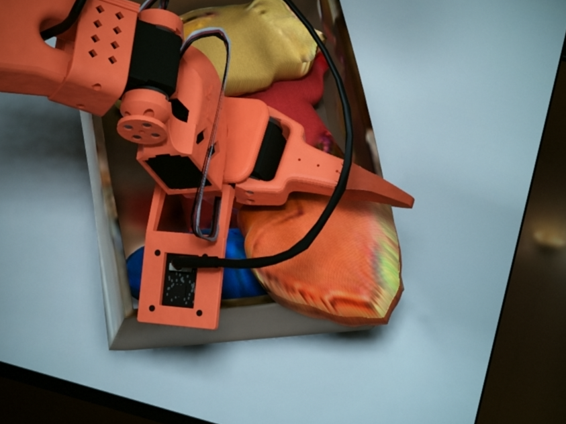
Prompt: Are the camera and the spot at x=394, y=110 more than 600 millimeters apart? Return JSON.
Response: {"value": true}

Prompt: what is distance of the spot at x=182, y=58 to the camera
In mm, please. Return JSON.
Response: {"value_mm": 1044}

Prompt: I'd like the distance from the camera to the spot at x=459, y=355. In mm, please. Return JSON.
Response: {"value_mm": 1196}

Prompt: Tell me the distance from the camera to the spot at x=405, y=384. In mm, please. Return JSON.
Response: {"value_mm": 1184}

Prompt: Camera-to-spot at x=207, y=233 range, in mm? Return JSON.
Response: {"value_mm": 1155}

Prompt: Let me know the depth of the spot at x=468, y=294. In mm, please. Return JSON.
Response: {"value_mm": 1214}

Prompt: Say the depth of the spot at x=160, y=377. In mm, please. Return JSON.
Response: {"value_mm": 1169}

